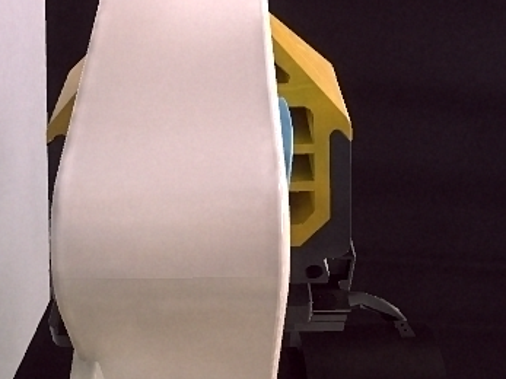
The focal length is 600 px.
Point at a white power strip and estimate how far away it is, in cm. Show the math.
Position in the image: (146, 306)
Endpoints: (54, 188), (288, 193)
Span in the image = √((288 − 54)² + (193 − 188)²) = 234 px
Physical span ≈ 2.7 cm
Distance from the camera = focal length × physical span ÷ span in the image = 600 × 2.7 ÷ 234 = 6.9 cm
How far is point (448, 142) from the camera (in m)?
1.385
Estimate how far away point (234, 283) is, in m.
0.069
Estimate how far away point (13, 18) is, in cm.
44.2
